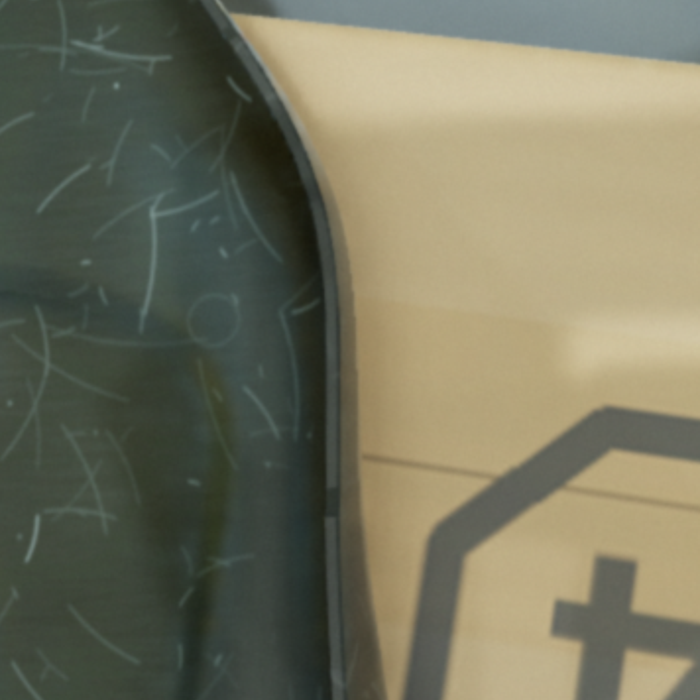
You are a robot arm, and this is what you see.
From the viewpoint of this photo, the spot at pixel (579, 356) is 0.195 metres away.
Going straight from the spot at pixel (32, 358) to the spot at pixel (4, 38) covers 0.052 metres.
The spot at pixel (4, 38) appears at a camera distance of 0.205 metres.
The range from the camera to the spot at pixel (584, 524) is 0.192 metres.
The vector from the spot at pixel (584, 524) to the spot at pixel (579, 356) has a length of 0.026 metres.
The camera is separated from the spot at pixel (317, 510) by 0.183 metres.
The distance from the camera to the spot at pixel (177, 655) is 0.187 metres.
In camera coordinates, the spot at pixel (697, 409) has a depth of 0.191 metres.
